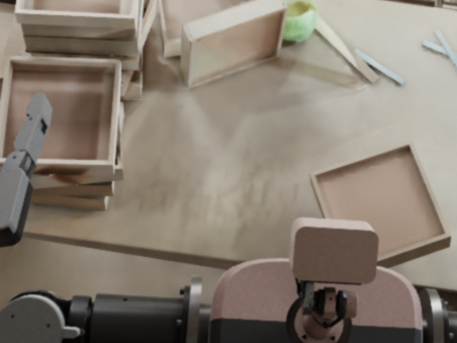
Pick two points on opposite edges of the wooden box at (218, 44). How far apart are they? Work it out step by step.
Physical size: about 21.7 cm
Edges: (181, 58), (286, 20)
Apparent size = sqrt((286 - 181)^2 + (58 - 20)^2) = 112 px
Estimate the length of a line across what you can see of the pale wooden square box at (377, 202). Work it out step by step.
Physical size: about 20.8 cm
Edges: (362, 156), (399, 264)
Apparent size = sqrt((399 - 362)^2 + (264 - 156)^2) = 114 px
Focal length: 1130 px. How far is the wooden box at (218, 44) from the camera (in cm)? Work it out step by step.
Depth = focal length * physical size / apparent size = 1130 * 21.7 / 112 = 218.9 cm
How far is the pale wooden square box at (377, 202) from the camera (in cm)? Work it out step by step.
Depth = focal length * physical size / apparent size = 1130 * 20.8 / 114 = 206.2 cm
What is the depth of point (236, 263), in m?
2.191
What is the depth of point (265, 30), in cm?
224.0
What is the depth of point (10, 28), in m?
2.289
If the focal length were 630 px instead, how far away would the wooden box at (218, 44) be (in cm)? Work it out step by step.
Depth = focal length * physical size / apparent size = 630 * 21.7 / 112 = 122.1 cm
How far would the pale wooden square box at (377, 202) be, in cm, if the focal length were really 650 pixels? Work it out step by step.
Depth = focal length * physical size / apparent size = 650 * 20.8 / 114 = 118.6 cm
